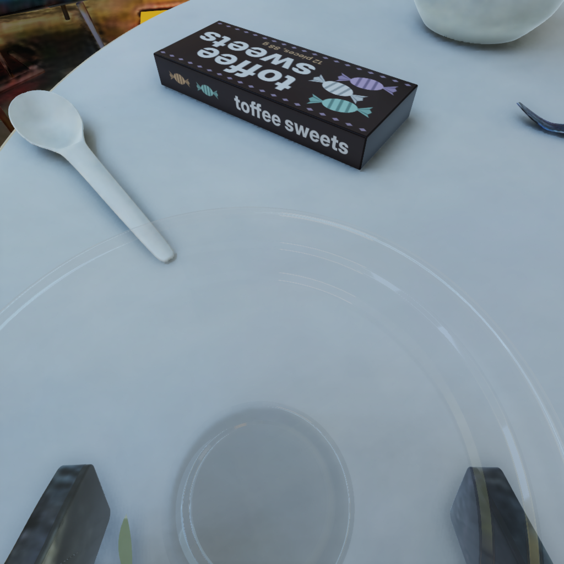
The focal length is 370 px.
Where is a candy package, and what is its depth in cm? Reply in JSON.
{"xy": [342, 110], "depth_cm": 19.9}
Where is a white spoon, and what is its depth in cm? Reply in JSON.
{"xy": [57, 119], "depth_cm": 21.7}
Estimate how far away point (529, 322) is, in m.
0.15
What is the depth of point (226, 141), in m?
0.22
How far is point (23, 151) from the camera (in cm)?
21.2
